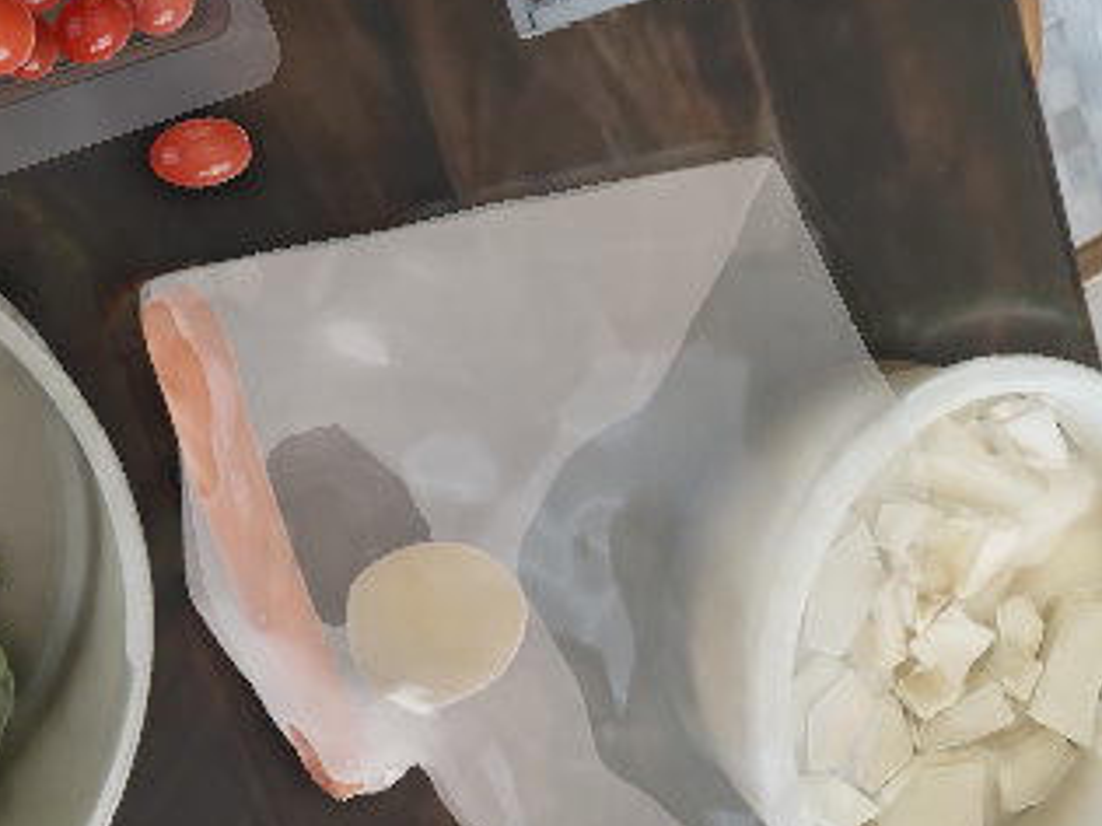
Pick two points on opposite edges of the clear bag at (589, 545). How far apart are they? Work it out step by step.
True size ≈ 23.8 cm
Endpoints: (203, 617), (926, 484)
Size in pixels = √((926 − 203)² + (617 − 484)²) = 735 px
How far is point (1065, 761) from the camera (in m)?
0.525
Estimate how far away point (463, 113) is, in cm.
47.0
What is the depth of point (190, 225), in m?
0.433
